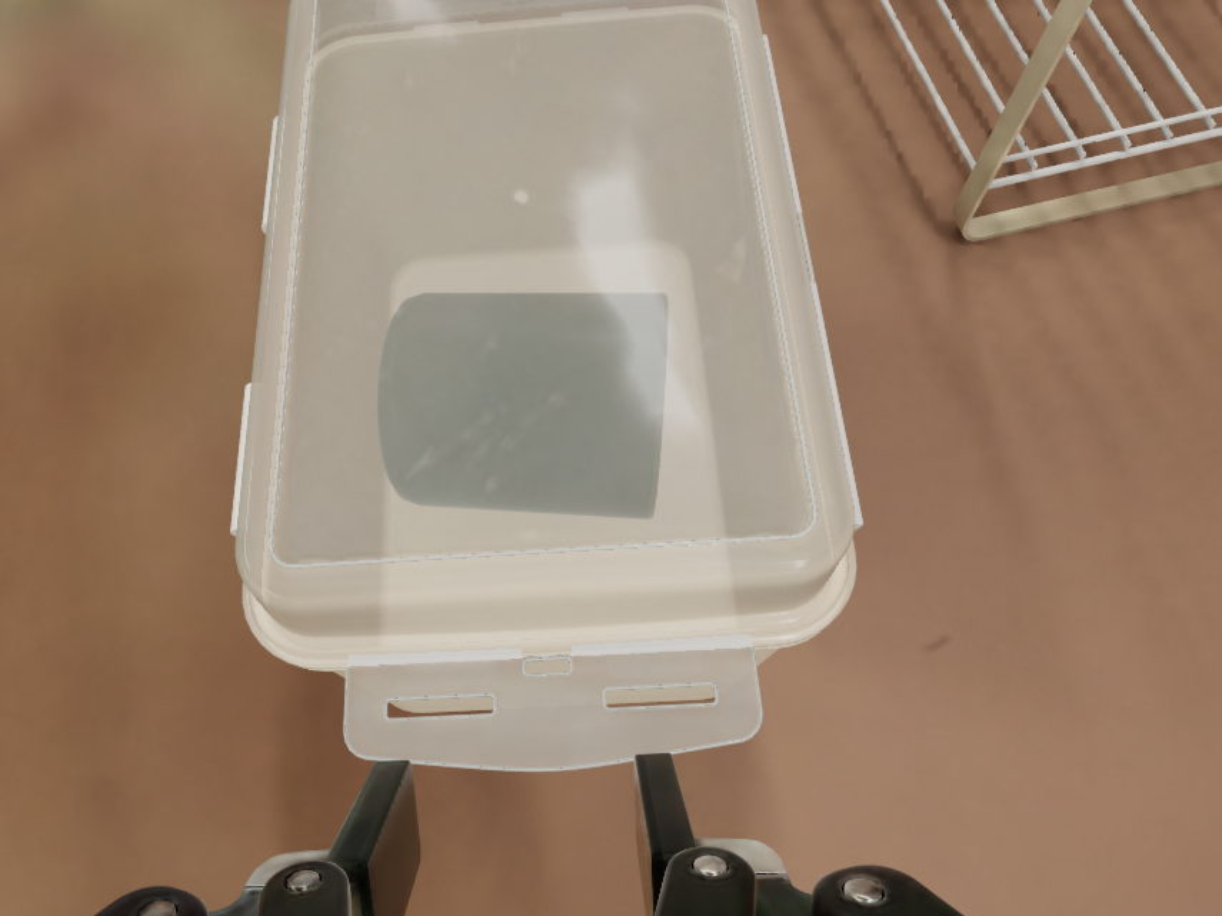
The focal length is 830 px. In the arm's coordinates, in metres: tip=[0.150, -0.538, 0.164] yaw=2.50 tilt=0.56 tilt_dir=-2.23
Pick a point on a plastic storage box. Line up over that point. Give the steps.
Plastic storage box: pixel (510, 223)
Spot straight below the gripper: (556, 830)
Error right in the image ≈ 0.000 m
Error up in the image ≈ 0.137 m
Image right, in the arm's axes = (cos(yaw), sin(yaw)) = (cos(2.50), sin(2.50)) = (-0.801, 0.598)
Image up, in the arm's axes = (-sin(yaw), cos(yaw)) = (-0.598, -0.801)
Move = error right × image right + error up × image up = 0.000 × (-0.801, 0.598) + 0.137 × (-0.598, -0.801) = (-0.082, -0.110) m
Target = tip + move = (0.150, -0.538) + (-0.082, -0.110) = (0.068, -0.648) m
Distance to move = √((-0.082)² + (-0.110)²) = 0.137 m
Lined up to begin with (within 0.02 m)? 0.137 ≥ 0.02, so no
